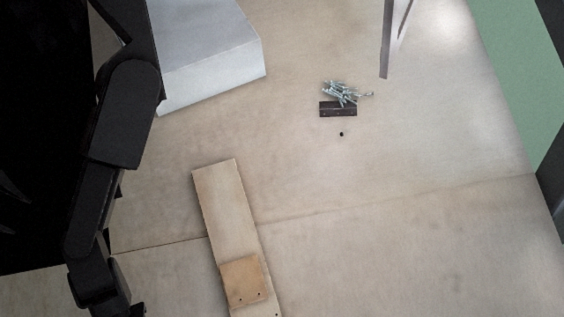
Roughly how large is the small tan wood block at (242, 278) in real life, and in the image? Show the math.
Physical size ≈ 8.0 cm
Edge pixels: (237, 259), (249, 303)
Size in pixels = √((249 − 237)² + (303 − 259)²) = 46 px
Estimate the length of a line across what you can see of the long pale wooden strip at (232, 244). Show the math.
Physical size ≈ 8.3 cm
Edge pixels: (212, 250), (258, 237)
Size in pixels = √((258 − 212)² + (250 − 237)²) = 48 px
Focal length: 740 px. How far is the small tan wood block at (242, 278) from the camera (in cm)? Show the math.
Distance = focal length × physical size / size in pixels = 740 × 8.0 / 46 = 128.7 cm
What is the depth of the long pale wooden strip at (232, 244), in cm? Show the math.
Distance = focal length × physical size / size in pixels = 740 × 8.3 / 48 = 128.0 cm
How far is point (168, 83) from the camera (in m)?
1.353
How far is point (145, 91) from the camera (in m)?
1.126
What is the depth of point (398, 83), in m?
1.430
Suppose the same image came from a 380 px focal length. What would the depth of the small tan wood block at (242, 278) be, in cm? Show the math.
Distance = focal length × physical size / size in pixels = 380 × 8.0 / 46 = 66.1 cm
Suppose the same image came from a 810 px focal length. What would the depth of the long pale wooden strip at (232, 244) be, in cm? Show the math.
Distance = focal length × physical size / size in pixels = 810 × 8.3 / 48 = 140.1 cm
